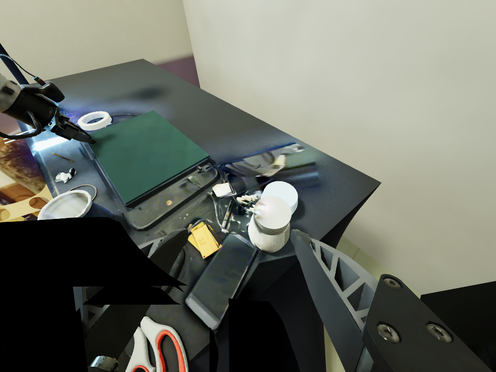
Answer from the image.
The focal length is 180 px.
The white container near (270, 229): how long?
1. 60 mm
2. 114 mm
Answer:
2
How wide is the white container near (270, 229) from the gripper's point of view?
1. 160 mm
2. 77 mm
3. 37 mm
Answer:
2
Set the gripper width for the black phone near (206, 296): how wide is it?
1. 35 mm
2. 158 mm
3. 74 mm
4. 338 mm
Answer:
3
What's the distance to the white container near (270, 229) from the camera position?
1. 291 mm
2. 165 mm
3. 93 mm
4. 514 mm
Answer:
1
